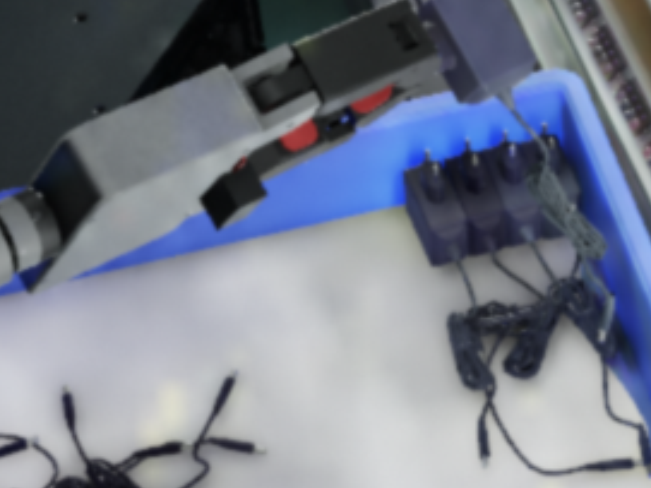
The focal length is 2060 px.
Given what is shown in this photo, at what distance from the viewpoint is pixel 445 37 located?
1.336 metres

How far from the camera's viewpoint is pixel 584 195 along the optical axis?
1.668 m

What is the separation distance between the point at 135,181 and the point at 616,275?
593 millimetres

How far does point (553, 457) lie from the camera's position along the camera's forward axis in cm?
156.8

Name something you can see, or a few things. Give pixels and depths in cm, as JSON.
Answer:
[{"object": "adapter", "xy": [467, 44], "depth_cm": 133.1}]

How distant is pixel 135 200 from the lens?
1165mm

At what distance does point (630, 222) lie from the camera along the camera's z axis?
156.8 centimetres

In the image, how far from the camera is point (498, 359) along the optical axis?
1629 millimetres

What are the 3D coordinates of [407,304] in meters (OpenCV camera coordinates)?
(0.066, 0.049, 1.669)

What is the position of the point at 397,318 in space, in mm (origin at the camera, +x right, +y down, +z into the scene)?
(58, 60, 1660)

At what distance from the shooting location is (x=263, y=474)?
5.178ft

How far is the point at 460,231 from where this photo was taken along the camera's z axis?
5.427 feet

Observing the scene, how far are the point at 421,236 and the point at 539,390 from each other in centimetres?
17.1
